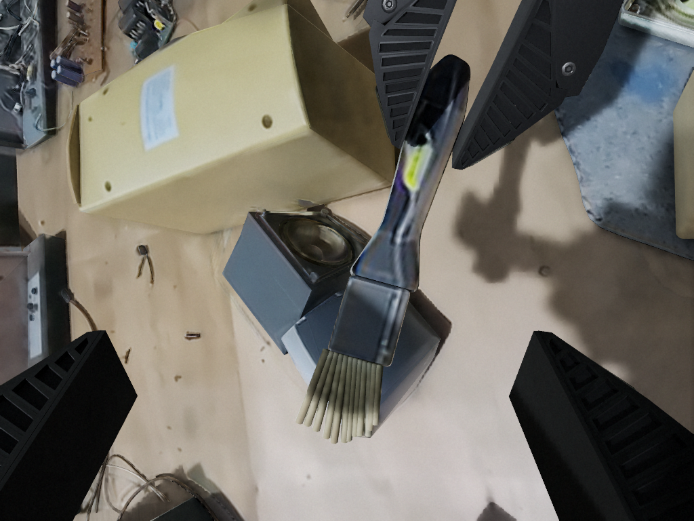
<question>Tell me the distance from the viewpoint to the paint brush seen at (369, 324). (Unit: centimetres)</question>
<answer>approximately 16.5cm</answer>
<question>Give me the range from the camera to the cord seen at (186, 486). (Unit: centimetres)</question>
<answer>approximately 49.0cm</answer>
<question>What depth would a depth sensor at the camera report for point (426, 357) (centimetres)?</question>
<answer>approximately 32.7cm</answer>
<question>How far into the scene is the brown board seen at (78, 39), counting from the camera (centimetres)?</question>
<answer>approximately 66.8cm</answer>
